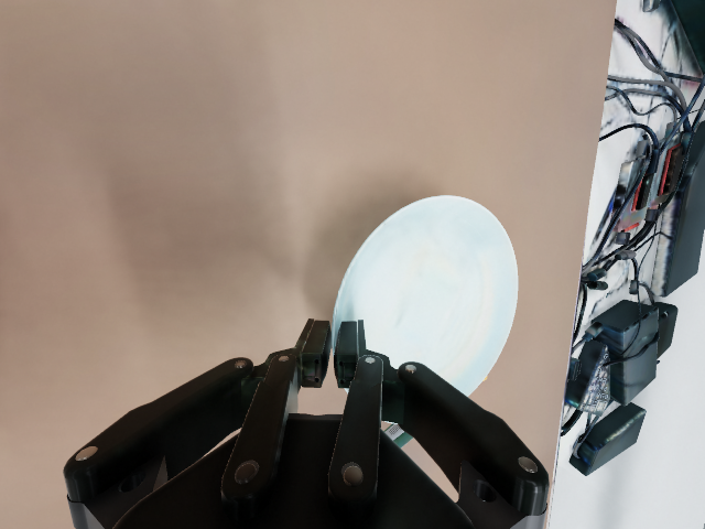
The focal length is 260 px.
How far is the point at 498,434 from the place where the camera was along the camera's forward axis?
0.078 metres

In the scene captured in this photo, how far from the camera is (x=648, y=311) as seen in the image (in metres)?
0.399

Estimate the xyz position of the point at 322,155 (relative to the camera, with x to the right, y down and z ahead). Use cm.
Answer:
(-2.7, -9.7, 23.0)

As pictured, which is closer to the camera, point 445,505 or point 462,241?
point 445,505

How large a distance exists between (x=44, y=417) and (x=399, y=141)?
0.375 m

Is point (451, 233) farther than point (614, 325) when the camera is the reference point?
No

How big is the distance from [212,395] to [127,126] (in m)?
0.202

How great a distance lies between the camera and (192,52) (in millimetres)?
188

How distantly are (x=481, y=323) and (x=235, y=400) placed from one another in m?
0.227

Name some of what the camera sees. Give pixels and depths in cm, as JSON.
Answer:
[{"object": "dark box", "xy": [585, 399], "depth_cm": 41.3}]

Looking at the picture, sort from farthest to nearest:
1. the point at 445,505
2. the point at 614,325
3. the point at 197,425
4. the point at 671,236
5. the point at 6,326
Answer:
the point at 671,236, the point at 614,325, the point at 6,326, the point at 197,425, the point at 445,505

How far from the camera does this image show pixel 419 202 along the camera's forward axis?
0.569ft

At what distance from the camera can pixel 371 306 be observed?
0.645ft

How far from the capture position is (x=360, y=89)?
231 mm

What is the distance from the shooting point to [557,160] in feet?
1.058

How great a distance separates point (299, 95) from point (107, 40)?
5.02 inches

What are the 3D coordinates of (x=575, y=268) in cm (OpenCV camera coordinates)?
(32.3, 0.6, 37.1)

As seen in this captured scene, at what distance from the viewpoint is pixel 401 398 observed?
10.9cm
